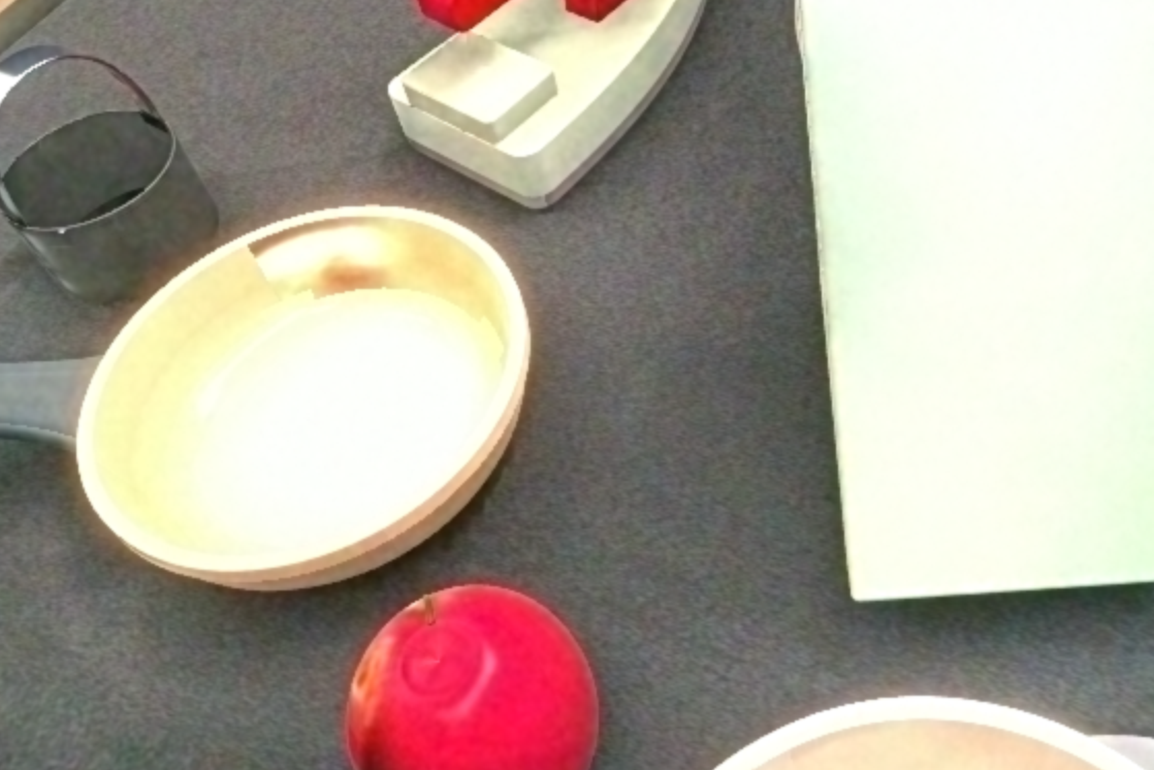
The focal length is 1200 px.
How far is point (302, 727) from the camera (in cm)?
27.8
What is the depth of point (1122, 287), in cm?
24.2
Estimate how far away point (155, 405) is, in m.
0.331
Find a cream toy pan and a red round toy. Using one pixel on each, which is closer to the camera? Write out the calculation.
Cream toy pan: pixel (399, 403), depth ~ 33.6 cm
Red round toy: pixel (498, 676), depth ~ 22.9 cm
Compare the depths: 22.9 < 33.6
Closer: red round toy
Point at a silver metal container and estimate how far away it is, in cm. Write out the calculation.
Location: (143, 246)
Opposite edges: (11, 227), (160, 115)
Apparent size = sqrt((160 - 11)**2 + (227 - 115)**2) = 186 px
True size ~ 5.5 cm
Depth = focal length * true size / apparent size = 1200 * 5.5 / 186 = 35.5 cm
